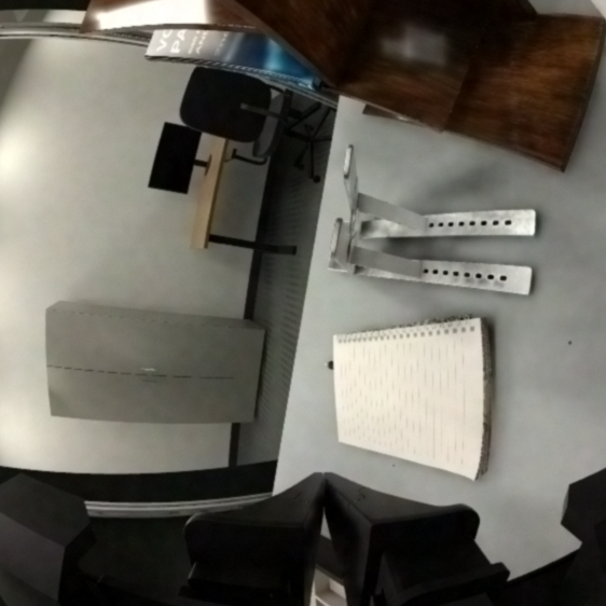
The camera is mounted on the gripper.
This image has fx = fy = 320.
fingers-to-brown wooden shelf located at <393, 22> vertical offset, tool frame	Up: 347 mm
Up or down in image to aim the jaws at the metal book stand located at <352, 230>	Up
jaw alignment to the white notebook located at <439, 373>	Right: 103 mm, then up: 21 mm
gap fingertips the spot at <434, 159>	303 mm
lateral gap from the jaws to the metal book stand located at <352, 230>	Right: 26 mm
TCP advance needed to reach the metal book stand located at <352, 230>	101 mm
